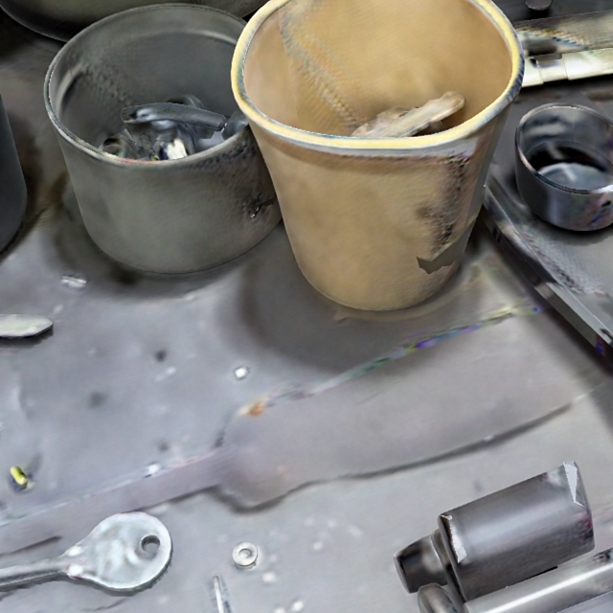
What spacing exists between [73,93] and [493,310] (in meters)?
0.143

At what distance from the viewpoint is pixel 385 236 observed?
31.1 centimetres

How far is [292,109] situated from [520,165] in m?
0.069

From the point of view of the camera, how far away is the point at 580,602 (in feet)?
0.742

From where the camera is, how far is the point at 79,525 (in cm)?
30.8

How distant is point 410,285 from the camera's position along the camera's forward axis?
334 millimetres

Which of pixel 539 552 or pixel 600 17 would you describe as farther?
pixel 600 17

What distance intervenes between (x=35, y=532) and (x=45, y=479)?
0.016 meters

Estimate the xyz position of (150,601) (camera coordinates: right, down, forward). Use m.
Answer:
(-0.039, 0.074, 0.294)

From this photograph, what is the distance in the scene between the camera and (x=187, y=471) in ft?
1.037

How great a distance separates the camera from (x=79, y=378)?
13.26 inches

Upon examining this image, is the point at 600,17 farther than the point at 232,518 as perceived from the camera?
Yes

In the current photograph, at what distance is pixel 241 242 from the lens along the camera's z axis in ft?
1.168

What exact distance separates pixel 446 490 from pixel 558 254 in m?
0.082

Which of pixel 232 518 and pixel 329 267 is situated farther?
pixel 329 267

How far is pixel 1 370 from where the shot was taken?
1.117 feet

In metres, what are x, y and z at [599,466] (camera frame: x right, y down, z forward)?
(0.077, 0.042, 0.310)

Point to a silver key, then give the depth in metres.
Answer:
(120, 544), 0.300 metres
